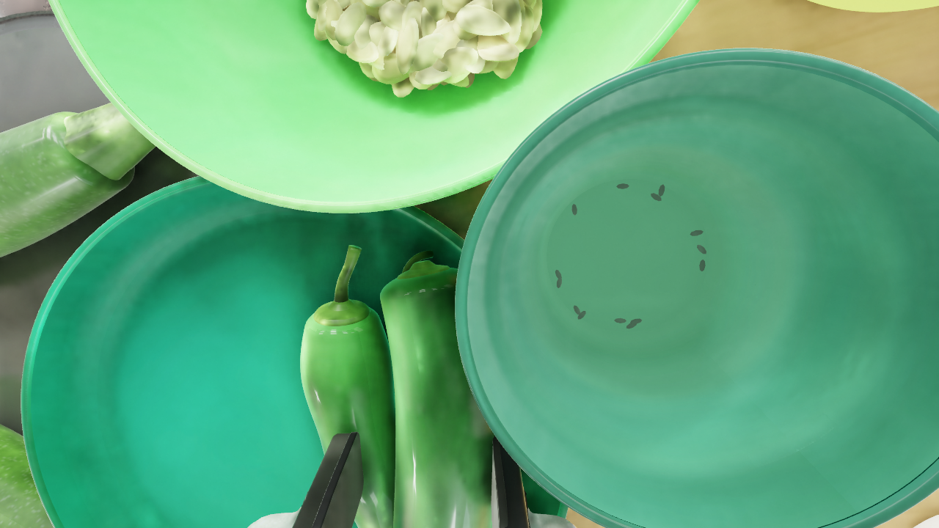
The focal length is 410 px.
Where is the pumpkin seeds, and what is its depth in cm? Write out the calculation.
Pixel: (414, 61)
Edges: (383, 82), (433, 19)
Apparent span = √((433 - 383)² + (82 - 19)²) = 80 px
Real span ≈ 2.5 cm
Distance = focal length · real span / apparent span = 410 · 2.5 / 80 = 12.8 cm
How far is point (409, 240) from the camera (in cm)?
14.0
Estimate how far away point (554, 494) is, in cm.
6.8
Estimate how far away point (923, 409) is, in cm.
6.1
